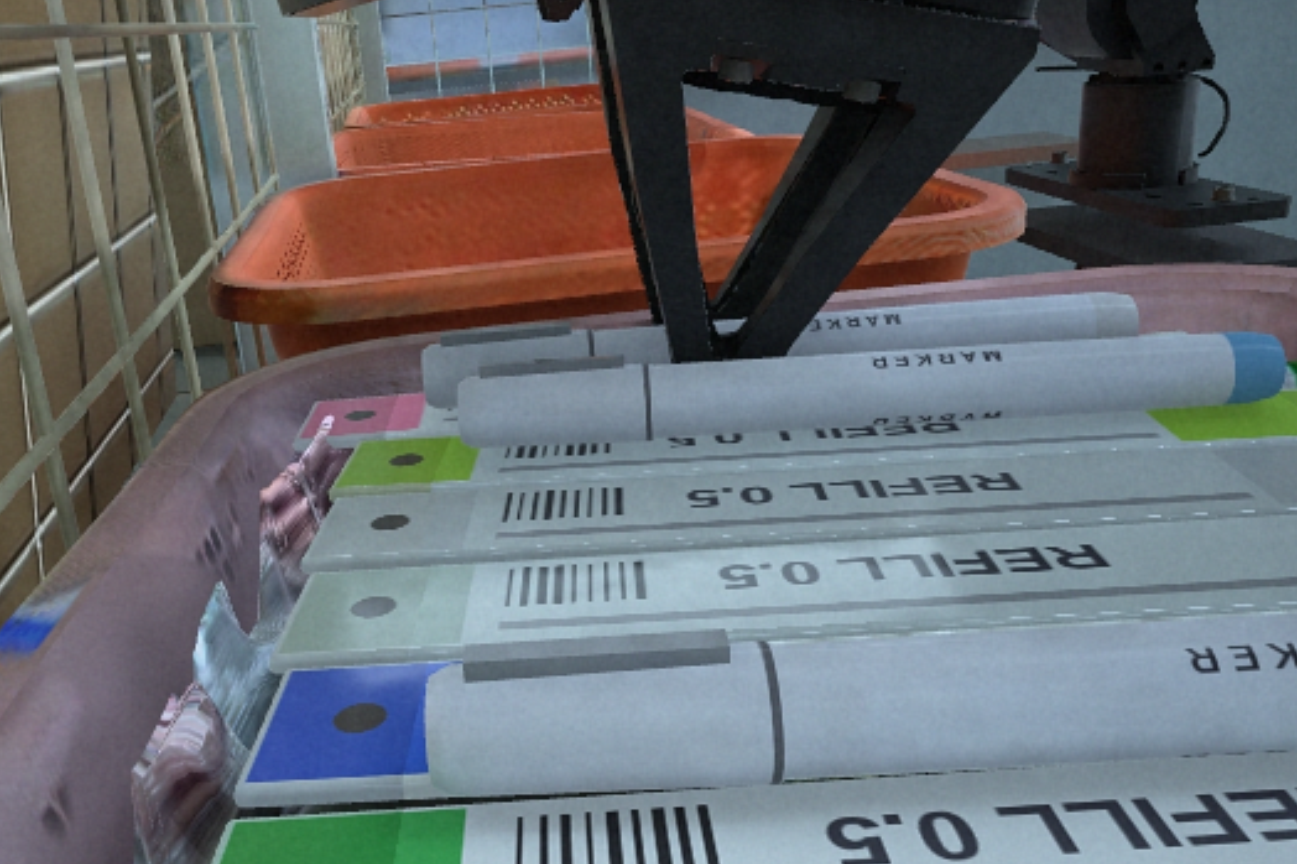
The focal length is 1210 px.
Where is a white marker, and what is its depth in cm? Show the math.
Position in the image: (993, 721)
Edges: (1079, 626), (1087, 762)
Apparent span = sqrt((1087 - 1079)**2 + (762 - 626)**2) = 136 px
Physical span ~ 1.3 cm
Distance = focal length * physical span / apparent span = 1210 * 1.3 / 136 = 11.6 cm
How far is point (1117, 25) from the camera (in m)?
0.67
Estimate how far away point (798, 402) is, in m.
0.21
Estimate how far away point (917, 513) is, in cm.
17.9
